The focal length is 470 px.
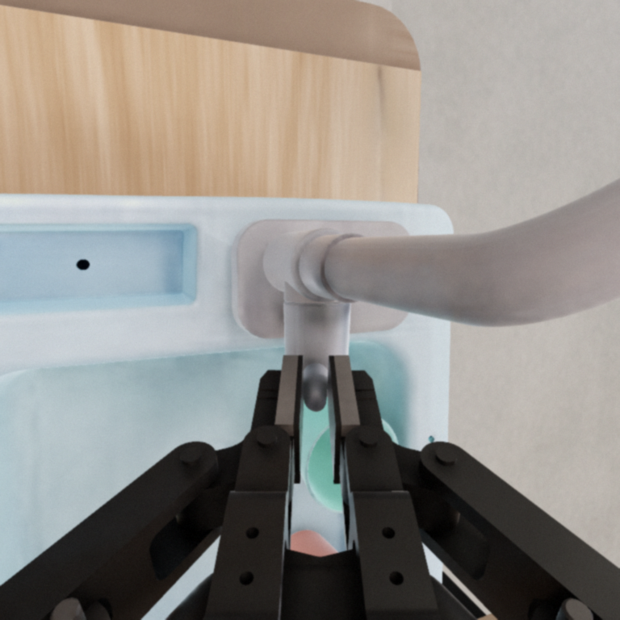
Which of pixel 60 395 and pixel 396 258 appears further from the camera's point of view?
pixel 60 395

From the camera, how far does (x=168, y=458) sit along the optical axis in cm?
11.5

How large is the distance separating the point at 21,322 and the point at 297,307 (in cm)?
10.8

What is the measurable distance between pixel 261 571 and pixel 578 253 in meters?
0.077

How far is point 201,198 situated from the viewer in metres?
0.204

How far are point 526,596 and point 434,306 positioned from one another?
0.061m

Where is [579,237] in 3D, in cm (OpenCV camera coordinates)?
(4.5, -1.2, 7.8)

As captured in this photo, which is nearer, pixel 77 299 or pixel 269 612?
pixel 269 612

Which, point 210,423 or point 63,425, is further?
point 210,423

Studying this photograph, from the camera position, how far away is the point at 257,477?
0.109m

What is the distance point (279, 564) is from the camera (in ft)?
0.278

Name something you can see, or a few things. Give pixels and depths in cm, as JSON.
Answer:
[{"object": "gray toy faucet spout", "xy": [438, 285], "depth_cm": 9.6}]

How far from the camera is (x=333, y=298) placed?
0.155 m

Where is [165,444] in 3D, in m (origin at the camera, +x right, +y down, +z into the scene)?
(-0.081, 0.075, 0.264)

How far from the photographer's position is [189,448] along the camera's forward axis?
0.378ft

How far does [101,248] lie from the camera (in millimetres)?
225

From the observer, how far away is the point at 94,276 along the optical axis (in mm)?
225
